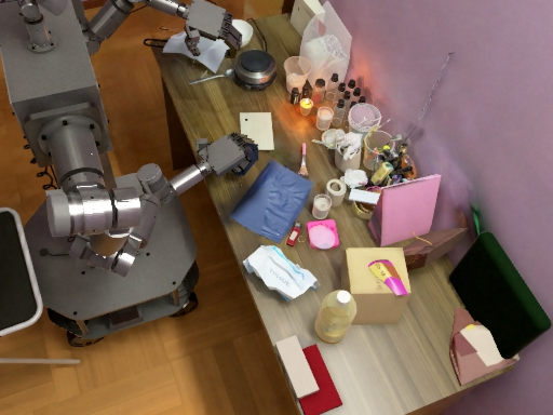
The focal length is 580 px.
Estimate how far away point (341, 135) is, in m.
1.823
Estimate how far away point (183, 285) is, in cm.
213.2
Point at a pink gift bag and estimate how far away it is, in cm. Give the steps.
Location: (394, 214)
Edge pixels: (369, 220), (435, 204)
Size in the image = √((435 - 369)² + (220 - 204)²) = 68 px
Actual size ≈ 19.0 cm
Depth = focal length · actual size / size in the image = 580 · 19.0 / 68 = 162.1 cm
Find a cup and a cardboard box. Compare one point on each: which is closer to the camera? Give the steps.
Cup: pixel (347, 156), depth ≈ 176.1 cm
Cardboard box: pixel (375, 307), depth ≈ 153.4 cm
Compare the depths: 153.4 < 176.1
Closer: cardboard box
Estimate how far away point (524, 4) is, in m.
1.163
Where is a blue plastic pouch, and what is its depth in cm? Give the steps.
Location: (275, 197)
Edge pixels: (249, 187), (297, 216)
Size in the image = √((297 - 249)² + (216 - 187)²) = 56 px
Actual size ≈ 17.4 cm
Depth = focal length · actual size / size in the image = 580 · 17.4 / 56 = 180.2 cm
